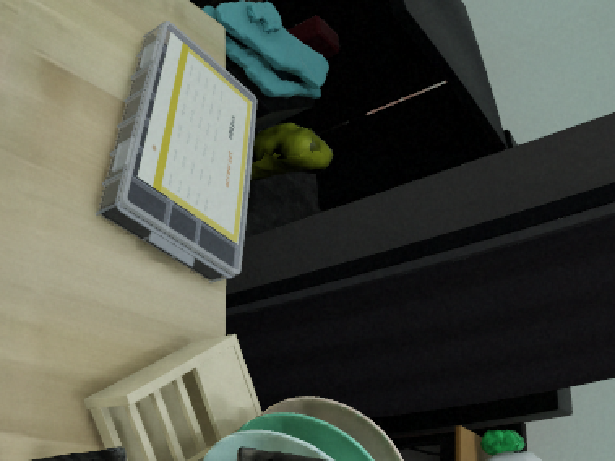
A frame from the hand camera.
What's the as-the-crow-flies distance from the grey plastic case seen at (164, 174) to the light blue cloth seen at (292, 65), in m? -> I get 1.14m.
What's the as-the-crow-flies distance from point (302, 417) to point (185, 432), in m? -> I get 0.12m.
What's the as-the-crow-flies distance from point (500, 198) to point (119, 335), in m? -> I get 1.03m.
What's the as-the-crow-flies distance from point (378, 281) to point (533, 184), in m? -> I get 0.41m.
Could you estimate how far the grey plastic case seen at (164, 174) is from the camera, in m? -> Depth: 0.43m.
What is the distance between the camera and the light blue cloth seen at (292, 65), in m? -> Somewhere near 1.50m.
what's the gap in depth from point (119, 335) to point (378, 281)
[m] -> Something like 0.98m.
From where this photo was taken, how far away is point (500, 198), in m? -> Somewhere near 1.26m.
